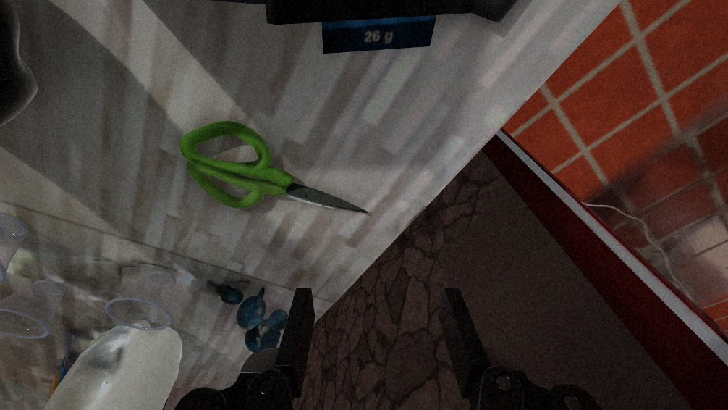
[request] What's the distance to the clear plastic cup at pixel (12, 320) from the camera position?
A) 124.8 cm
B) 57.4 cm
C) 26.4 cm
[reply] C) 26.4 cm
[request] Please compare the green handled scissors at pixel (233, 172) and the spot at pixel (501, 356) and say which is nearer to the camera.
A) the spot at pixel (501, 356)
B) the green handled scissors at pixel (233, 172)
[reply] A) the spot at pixel (501, 356)
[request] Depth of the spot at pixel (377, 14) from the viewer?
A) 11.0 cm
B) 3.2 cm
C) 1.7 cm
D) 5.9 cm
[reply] A) 11.0 cm
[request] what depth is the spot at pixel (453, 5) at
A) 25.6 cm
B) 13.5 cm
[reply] B) 13.5 cm
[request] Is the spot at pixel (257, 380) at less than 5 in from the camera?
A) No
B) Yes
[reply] B) Yes
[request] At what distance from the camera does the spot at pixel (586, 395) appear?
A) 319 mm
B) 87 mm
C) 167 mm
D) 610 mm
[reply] B) 87 mm
